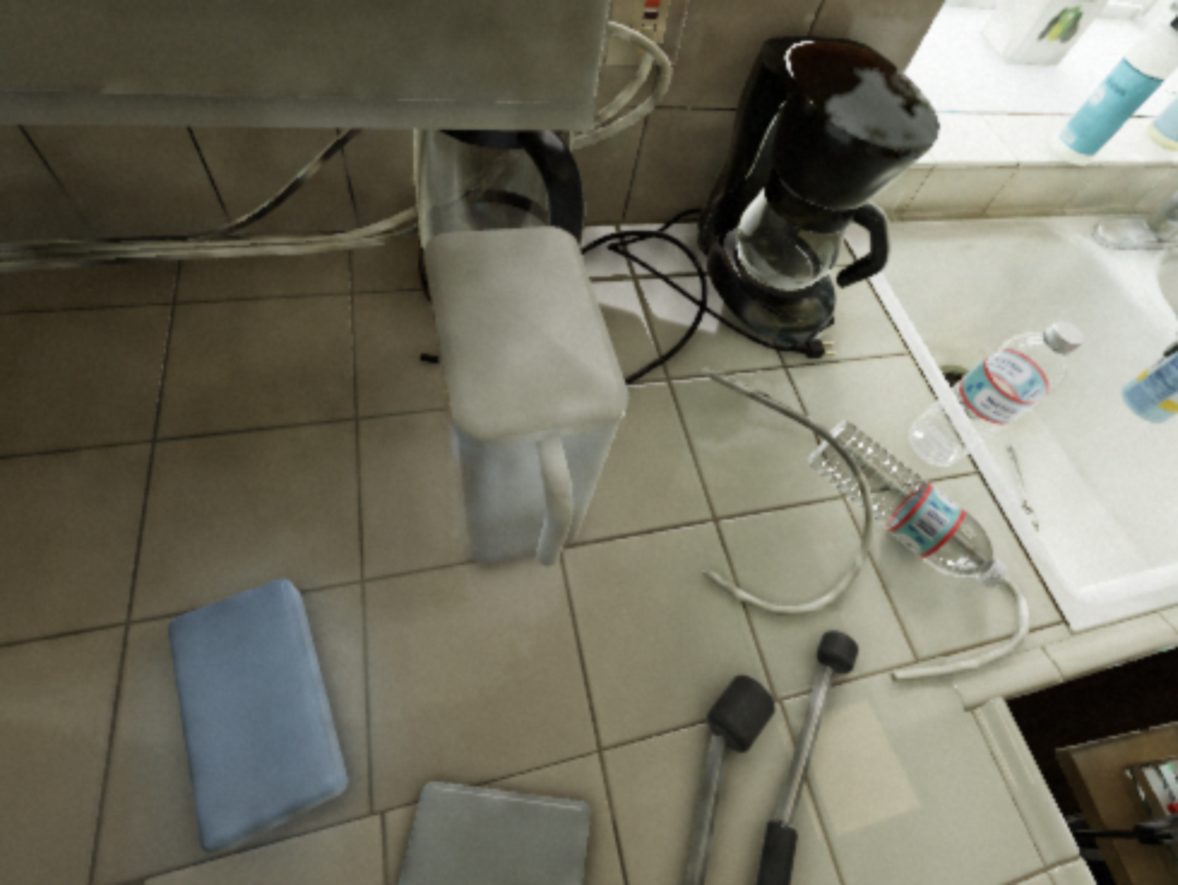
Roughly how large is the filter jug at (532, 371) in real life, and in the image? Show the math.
Actual span ≈ 21.7 cm
Edges: (512, 228), (558, 557)
Span in pixels = √((558 − 512)² + (557 − 228)²) = 332 px
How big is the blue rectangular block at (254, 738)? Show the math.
Actual span ≈ 14.9 cm
Edges: (220, 601), (277, 826)
Span in pixels = √((277 − 220)² + (826 − 601)²) = 232 px
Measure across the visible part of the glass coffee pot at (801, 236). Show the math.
Actual span ≈ 16.4 cm
Edges: (740, 216), (884, 266)
Span in pixels = √((884 − 740)² + (266 − 216)²) = 152 px
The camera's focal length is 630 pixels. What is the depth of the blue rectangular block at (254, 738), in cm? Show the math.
Distance = focal length × actual span / span in pixels = 630 × 14.9 / 232 = 40.5 cm
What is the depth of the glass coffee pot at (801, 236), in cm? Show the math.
Distance = focal length × actual span / span in pixels = 630 × 16.4 / 152 = 68.0 cm
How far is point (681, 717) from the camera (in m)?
0.497
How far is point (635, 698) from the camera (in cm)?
49.8
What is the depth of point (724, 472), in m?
0.625
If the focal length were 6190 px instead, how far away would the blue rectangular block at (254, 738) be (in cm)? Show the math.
Distance = focal length × actual span / span in pixels = 6190 × 14.9 / 232 = 397.5 cm
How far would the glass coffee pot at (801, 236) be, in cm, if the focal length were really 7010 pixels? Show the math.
Distance = focal length × actual span / span in pixels = 7010 × 16.4 / 152 = 756.3 cm
